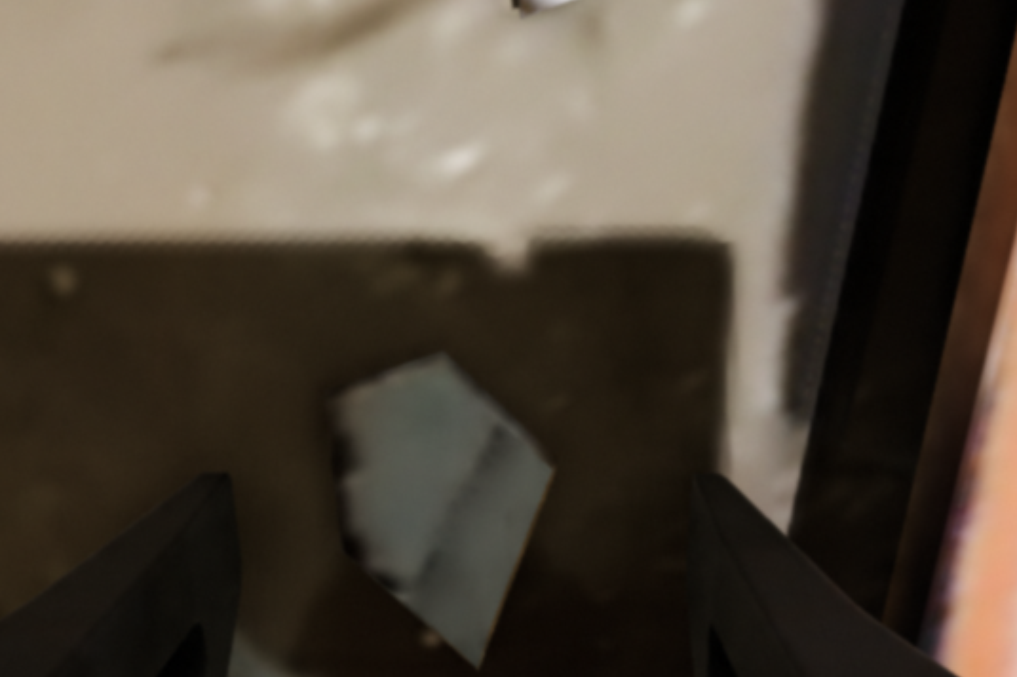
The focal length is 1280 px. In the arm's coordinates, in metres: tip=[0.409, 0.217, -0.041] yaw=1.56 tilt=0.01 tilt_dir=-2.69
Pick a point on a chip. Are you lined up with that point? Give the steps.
Chip: pixel (464, 474)
Going straight down, the gripper lands at: (466, 479)
Offset right in the picture ≈ 0.000 m
Offset up in the picture ≈ 0.001 m
Picture right, in the arm's axes = (cos(yaw), sin(yaw)) = (cos(1.56), sin(1.56)) = (0.011, 1.000)
Picture up, in the arm's axes = (-sin(yaw), cos(yaw)) = (-1.000, 0.011)
Move = offset right × picture right + offset up × picture up = 0.000 × (0.011, 1.000) + 0.001 × (-1.000, 0.011) = (-0.001, 0.000) m
Goal = tip + move = (0.409, 0.217) + (-0.001, 0.000) = (0.408, 0.217) m
Distance to move = √((-0.001)² + 0.000²) = 0.001 m
Lined up (within 0.02 m)? 0.001 < 0.02, so yes
